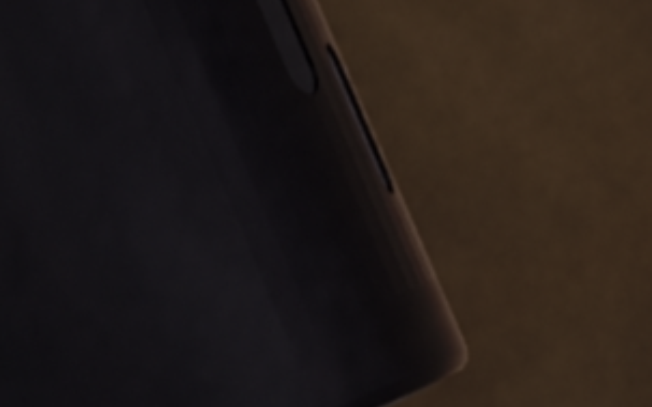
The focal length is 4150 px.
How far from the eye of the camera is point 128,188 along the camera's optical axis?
0.465 metres

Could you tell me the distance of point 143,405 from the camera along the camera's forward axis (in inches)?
18.23

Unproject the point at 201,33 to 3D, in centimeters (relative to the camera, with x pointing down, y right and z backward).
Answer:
(-1.9, -1.4, -47.1)

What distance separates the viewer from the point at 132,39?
46.7 cm

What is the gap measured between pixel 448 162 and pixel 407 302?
8.3 centimetres

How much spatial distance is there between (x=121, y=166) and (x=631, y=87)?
117 millimetres

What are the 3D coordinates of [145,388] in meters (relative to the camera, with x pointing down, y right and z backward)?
(0.021, -0.020, -0.463)

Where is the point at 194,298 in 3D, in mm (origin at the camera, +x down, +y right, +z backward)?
(11, -15, -465)

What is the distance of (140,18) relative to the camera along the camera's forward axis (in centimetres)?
46.8

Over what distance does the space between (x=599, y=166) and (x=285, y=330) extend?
10.5 cm

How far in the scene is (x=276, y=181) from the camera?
47.1 centimetres

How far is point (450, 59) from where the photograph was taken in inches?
22.14

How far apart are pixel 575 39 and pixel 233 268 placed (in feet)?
0.360

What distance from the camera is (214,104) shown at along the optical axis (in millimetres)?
470

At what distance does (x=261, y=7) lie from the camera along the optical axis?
1.574 feet

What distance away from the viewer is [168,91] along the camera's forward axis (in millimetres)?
468

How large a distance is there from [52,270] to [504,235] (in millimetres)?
112
